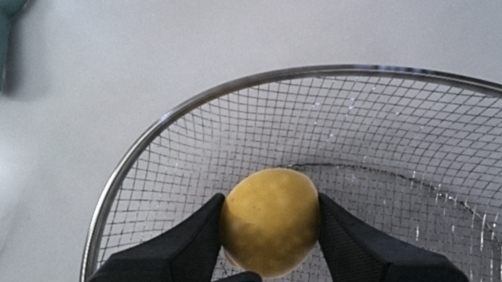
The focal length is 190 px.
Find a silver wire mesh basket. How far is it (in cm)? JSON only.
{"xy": [241, 82], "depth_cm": 10.6}
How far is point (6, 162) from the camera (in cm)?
17.5
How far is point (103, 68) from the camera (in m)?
0.189
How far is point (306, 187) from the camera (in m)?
0.106
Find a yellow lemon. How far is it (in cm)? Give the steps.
Location: (254, 218)
Endpoints: (269, 168), (269, 278)
Span in the image = 278 - 168 = 110 px
Actual span ≈ 5.6 cm
Distance from the camera = focal length × actual span / span in the image = 190 × 5.6 / 110 = 9.7 cm
